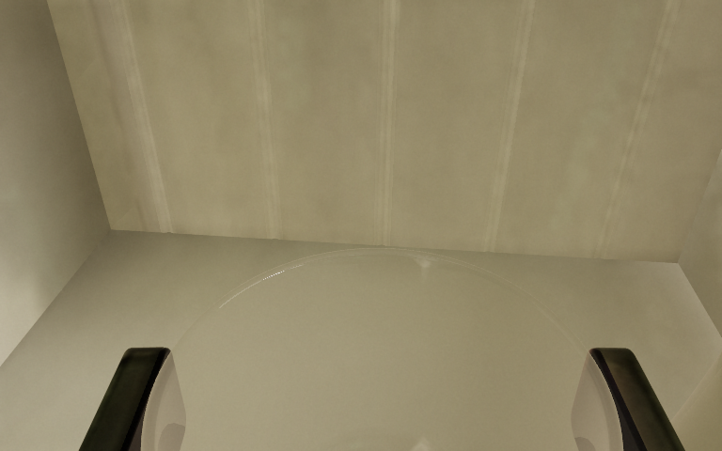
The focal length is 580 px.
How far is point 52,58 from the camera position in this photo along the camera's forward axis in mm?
298

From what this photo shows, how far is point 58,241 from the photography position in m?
0.313

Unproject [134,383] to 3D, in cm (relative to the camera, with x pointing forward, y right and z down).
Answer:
(9.4, -3.6, 2.5)

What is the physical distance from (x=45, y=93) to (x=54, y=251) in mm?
82

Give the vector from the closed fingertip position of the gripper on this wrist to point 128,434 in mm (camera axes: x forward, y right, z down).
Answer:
(-29, -37, 7)

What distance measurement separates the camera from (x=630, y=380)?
9.4 centimetres

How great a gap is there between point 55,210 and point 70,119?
0.051 meters

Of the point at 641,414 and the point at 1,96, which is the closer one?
the point at 641,414

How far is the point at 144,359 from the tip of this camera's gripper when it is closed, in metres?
0.043

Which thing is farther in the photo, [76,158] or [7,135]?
[76,158]

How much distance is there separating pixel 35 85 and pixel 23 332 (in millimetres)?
121

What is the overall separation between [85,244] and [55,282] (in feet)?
0.108

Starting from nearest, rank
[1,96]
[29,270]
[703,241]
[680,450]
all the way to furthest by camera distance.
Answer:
[680,450] < [1,96] < [29,270] < [703,241]

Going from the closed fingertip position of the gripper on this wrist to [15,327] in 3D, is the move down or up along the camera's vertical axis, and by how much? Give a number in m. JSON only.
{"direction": "down", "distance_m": 0.025}

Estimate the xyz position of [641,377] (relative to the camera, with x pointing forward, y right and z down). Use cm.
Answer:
(9.5, 4.6, 2.5)

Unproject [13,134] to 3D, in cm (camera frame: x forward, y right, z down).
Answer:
(27.3, -16.2, -4.2)

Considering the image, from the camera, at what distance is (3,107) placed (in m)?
0.265

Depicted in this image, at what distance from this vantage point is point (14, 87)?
27.1 centimetres

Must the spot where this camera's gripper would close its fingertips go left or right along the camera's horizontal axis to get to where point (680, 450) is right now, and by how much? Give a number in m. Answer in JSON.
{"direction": "right", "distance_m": 0.043}

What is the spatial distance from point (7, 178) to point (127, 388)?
0.223m

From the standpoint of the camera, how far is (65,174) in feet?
1.035

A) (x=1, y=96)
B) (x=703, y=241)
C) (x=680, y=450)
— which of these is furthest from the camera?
(x=703, y=241)

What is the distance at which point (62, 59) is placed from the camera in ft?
1.008

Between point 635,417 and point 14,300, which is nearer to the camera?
point 635,417

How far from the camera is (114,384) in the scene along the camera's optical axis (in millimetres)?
94

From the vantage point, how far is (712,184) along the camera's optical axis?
30.9 cm
